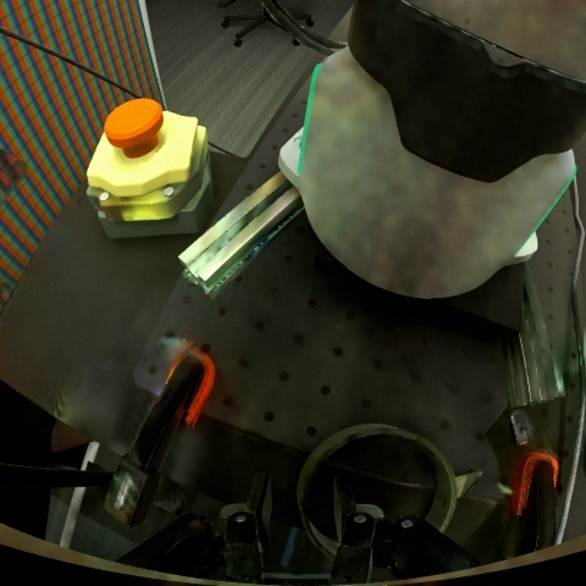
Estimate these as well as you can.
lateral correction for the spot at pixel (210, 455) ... left
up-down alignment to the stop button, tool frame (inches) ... 6.9 up
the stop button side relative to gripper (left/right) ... left
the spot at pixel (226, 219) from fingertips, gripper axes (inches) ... 1.9 to the left, 5.8 up, 2.3 forward
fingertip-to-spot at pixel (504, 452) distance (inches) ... 5.1
